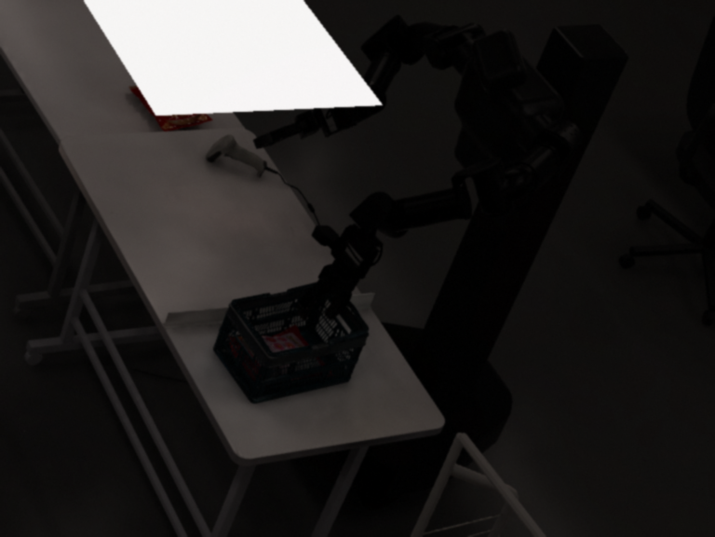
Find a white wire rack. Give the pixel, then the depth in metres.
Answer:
(453, 469), 3.575 metres

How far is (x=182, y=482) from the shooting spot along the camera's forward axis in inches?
182.40

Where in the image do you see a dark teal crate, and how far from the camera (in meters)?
(359, 329), 4.355 meters

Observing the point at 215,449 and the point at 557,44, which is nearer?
the point at 557,44

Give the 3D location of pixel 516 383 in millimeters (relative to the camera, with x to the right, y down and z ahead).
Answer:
(524, 380, 5860)

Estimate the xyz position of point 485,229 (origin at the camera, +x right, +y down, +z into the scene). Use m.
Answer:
(0.353, -0.107, 4.895)

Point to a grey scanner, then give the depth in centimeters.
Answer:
(233,152), 493.7 centimeters

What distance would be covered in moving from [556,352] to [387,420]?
1794 mm

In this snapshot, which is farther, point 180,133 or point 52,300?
point 52,300

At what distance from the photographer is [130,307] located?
555.1 cm

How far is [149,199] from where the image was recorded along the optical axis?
4742 mm

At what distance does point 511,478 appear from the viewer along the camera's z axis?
5.50 metres

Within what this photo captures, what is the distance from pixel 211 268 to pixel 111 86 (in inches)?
33.17

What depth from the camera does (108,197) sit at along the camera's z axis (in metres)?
4.69

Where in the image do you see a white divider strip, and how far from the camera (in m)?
[186,316], 4.383 m

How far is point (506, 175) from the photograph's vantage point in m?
4.17

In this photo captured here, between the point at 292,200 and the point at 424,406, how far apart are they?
0.80 m

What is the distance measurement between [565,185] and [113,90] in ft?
4.43

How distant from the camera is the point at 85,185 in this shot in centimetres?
470.1

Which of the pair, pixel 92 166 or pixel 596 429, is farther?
pixel 596 429

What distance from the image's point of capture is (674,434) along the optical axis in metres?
5.92
